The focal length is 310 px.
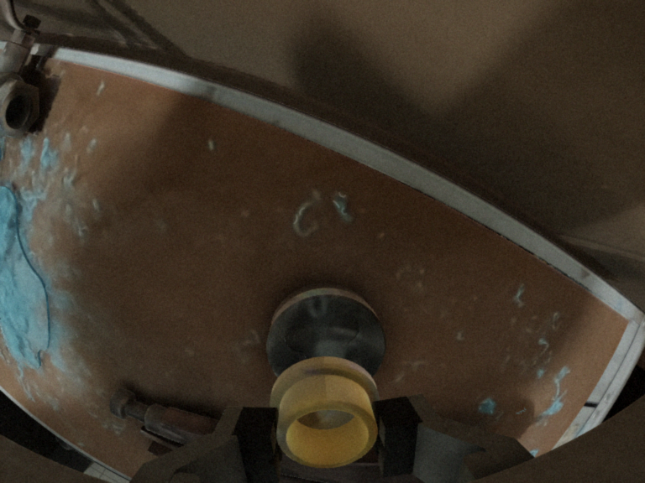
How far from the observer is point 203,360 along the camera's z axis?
0.141 metres

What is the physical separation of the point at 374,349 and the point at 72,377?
19.1 centimetres

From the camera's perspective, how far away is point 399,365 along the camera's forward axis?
146mm

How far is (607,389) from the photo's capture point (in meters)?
0.170

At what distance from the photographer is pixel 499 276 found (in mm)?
142

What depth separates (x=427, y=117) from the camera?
0.581 ft

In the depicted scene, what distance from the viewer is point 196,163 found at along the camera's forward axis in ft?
0.415

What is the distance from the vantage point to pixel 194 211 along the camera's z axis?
0.130 metres

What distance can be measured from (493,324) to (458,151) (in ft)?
0.410

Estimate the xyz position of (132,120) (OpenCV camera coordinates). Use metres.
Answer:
(-0.092, -0.059, 0.121)

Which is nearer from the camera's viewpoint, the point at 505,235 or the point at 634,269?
the point at 505,235

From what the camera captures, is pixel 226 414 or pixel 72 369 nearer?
pixel 226 414

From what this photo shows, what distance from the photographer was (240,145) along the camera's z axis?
127 mm

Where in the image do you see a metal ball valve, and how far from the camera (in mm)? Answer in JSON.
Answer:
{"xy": [14, 109], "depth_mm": 100}

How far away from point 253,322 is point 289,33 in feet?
0.507

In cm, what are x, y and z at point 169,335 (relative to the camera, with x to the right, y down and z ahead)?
(-7.8, 4.8, 13.8)

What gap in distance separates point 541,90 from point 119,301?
0.702 ft

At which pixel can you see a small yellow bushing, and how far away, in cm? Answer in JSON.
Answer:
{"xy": [323, 417], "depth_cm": 8.6}
